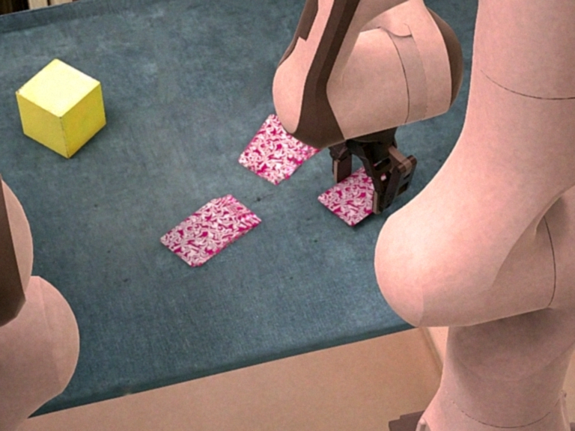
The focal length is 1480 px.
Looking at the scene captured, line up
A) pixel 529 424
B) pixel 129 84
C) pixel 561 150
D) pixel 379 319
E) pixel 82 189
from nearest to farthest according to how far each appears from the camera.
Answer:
pixel 561 150 → pixel 529 424 → pixel 379 319 → pixel 82 189 → pixel 129 84

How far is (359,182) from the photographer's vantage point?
5.570 feet

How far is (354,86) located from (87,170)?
46.8cm

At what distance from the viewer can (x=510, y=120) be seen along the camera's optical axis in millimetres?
1071

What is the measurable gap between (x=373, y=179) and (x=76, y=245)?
338mm

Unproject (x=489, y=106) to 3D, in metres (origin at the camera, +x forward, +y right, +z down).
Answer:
(1.081, 0.147, -0.079)

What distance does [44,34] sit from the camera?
1.879m

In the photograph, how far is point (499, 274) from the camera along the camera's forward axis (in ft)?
3.774

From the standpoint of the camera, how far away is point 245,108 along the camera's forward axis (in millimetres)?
1792

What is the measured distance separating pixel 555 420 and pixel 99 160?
652 mm

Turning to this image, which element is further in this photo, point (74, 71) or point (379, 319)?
point (74, 71)

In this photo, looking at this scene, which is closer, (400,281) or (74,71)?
(400,281)

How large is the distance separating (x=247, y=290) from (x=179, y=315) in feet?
0.262

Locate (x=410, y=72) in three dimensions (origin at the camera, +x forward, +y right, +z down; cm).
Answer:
(138.3, 11.5, -13.3)

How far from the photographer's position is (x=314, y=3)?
1.299m

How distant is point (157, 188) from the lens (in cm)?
170.8

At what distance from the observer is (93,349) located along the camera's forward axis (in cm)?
156.1
